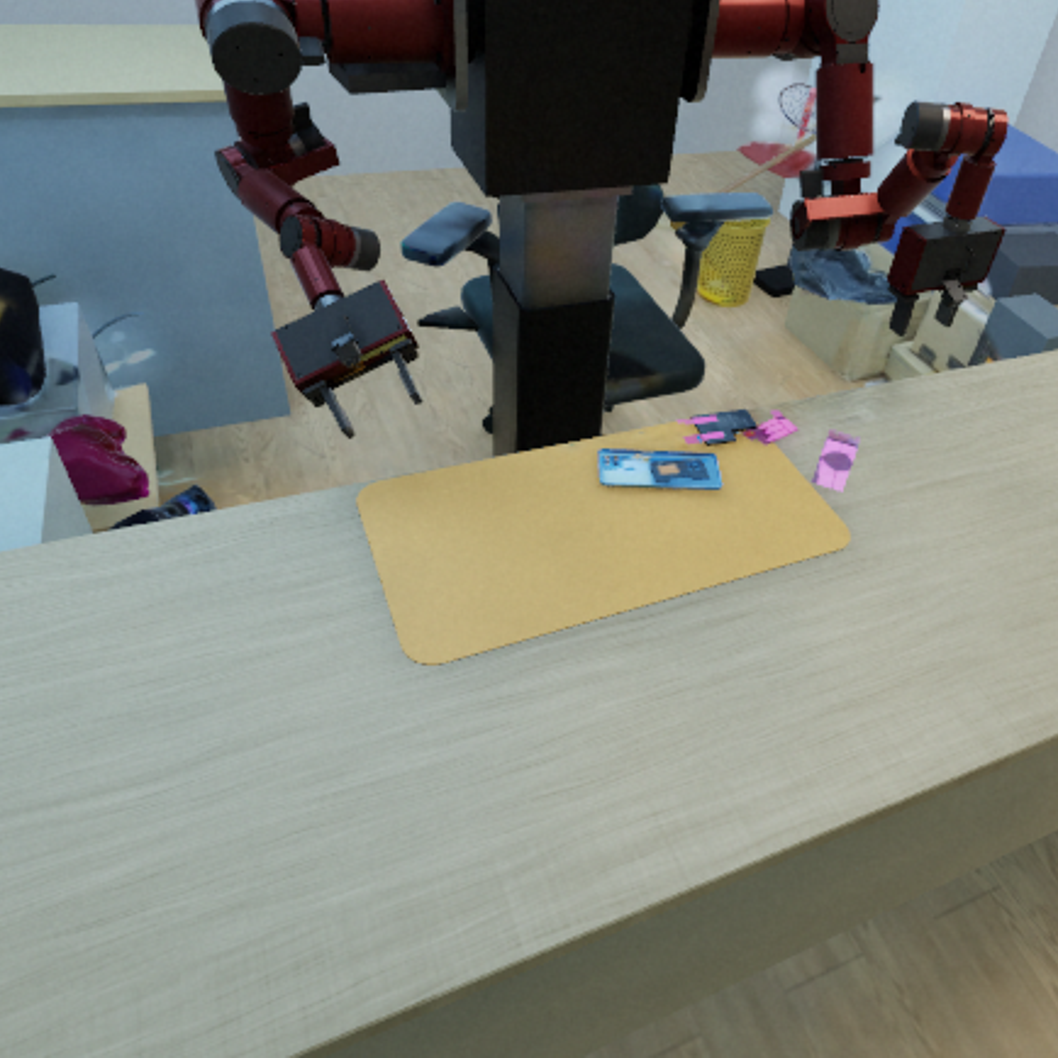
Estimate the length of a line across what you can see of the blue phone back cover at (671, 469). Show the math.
Real span ≈ 16.2 cm
Opposite edges: (599, 467), (719, 471)
Apparent span = √((719 - 599)² + (471 - 467)²) = 120 px
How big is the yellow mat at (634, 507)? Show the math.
Real span ≈ 56.9 cm
Opposite edges: (380, 581), (791, 463)
Apparent span = √((791 - 380)² + (581 - 463)²) = 428 px
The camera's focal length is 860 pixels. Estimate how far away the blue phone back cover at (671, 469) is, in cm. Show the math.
Distance from the camera = focal length · real span / apparent span = 860 · 16.2 / 120 = 116.1 cm
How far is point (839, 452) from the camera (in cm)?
123.6
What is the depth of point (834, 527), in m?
1.113
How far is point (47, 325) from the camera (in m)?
1.586
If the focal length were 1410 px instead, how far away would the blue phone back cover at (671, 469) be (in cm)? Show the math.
Distance from the camera = focal length · real span / apparent span = 1410 · 16.2 / 120 = 190.3 cm
